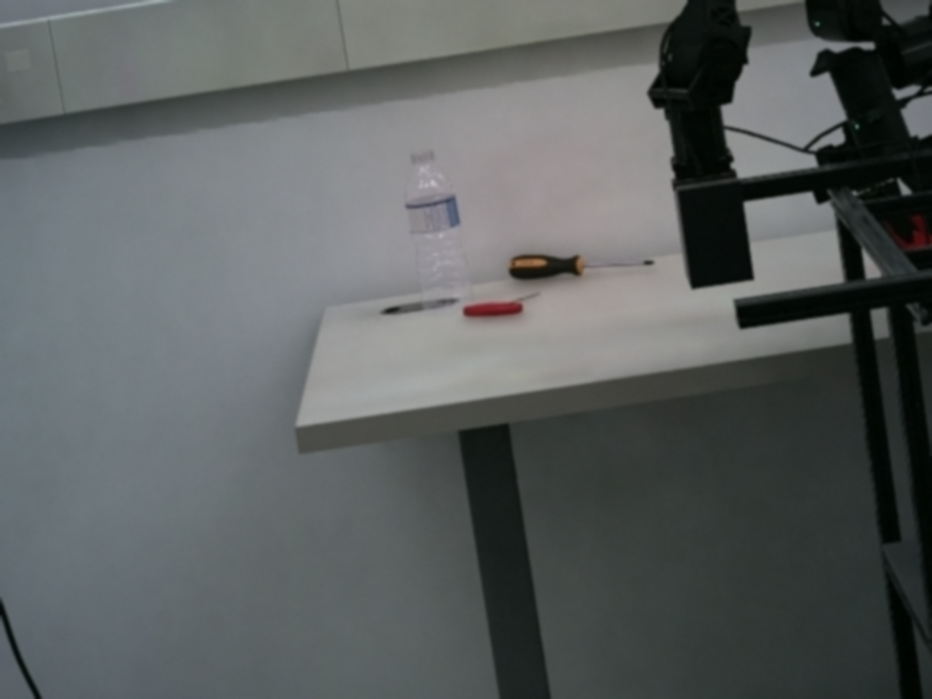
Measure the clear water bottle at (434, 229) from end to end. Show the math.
Real size ≈ 18.9 cm
Edges: (423, 163), (450, 315)
Size in pixels = √((450 − 423)² + (315 − 163)²) = 154 px
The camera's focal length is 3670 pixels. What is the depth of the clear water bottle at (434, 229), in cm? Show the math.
Depth = focal length × real size ÷ size in pixels = 3670 × 18.9 ÷ 154 = 450.4 cm
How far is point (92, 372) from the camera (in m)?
4.724
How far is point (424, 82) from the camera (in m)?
4.665
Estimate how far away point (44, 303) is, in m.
4.708
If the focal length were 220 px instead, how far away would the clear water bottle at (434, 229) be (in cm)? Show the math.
Depth = focal length × real size ÷ size in pixels = 220 × 18.9 ÷ 154 = 27.0 cm
